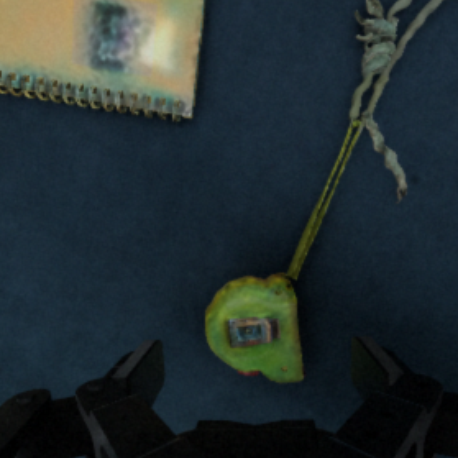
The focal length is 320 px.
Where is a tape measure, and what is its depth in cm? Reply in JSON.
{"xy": [268, 343], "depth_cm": 22.2}
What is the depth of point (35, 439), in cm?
9.3
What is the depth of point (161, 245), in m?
0.245
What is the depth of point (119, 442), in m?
0.069
